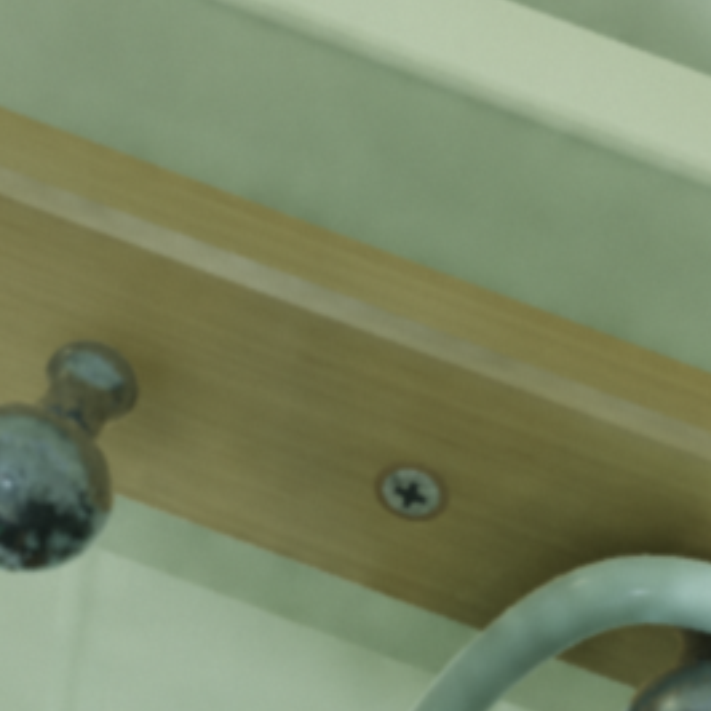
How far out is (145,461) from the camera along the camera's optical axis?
0.157 m

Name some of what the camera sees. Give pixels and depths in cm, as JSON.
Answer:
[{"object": "light blue clothes hanger", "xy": [656, 594], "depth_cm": 13.0}]

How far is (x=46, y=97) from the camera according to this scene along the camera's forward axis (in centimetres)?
14.6

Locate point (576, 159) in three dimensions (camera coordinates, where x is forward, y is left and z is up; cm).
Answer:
(13.4, -2.3, 2.0)

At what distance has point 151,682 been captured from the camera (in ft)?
0.794

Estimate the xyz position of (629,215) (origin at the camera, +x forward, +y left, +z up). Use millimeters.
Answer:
(136, -29, 15)

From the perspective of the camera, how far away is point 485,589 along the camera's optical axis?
0.508 ft

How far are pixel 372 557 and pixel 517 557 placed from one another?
0.019 m

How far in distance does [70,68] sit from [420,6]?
0.129 ft

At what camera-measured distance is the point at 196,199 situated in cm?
14.4

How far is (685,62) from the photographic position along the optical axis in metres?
0.150

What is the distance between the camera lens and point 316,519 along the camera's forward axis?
0.509 feet

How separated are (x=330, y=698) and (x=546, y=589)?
106mm

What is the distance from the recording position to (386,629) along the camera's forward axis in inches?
7.19
